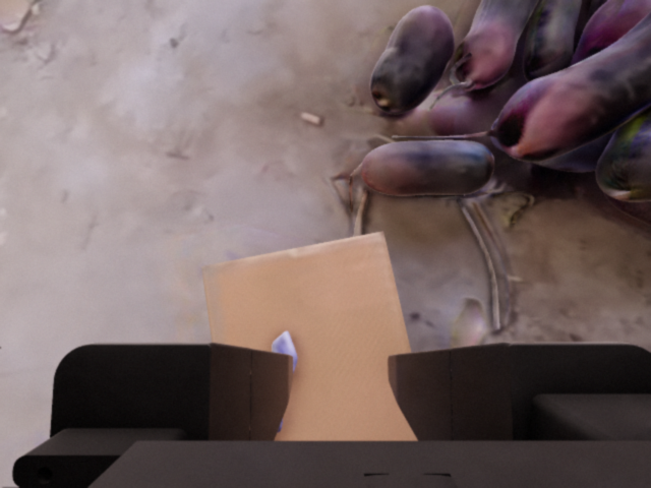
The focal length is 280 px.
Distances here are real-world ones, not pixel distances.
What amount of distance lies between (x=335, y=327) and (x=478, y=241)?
0.24 m

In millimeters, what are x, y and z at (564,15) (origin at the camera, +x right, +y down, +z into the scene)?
(273, -261, 315)

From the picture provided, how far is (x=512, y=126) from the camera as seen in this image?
0.884 ft

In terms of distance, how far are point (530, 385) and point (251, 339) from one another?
16.4 centimetres

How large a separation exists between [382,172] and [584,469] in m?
0.31

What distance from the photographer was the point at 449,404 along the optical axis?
0.07 m

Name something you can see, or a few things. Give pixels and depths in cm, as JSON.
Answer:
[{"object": "purple vegetable", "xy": [467, 159], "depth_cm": 29.8}]

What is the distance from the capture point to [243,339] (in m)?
0.19

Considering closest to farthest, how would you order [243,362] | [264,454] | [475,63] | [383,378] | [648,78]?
[264,454] < [243,362] < [383,378] < [648,78] < [475,63]

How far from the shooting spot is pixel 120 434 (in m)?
0.05

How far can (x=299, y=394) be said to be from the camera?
17.5cm

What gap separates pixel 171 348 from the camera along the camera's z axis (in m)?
0.05

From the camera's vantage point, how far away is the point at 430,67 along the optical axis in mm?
324

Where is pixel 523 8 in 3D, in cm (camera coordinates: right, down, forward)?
(23.1, -27.5, 32.1)

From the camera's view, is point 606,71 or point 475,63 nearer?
point 606,71

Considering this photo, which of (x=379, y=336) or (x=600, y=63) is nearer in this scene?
(x=379, y=336)

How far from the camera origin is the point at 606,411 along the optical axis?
1.76 inches

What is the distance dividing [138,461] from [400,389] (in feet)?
0.31
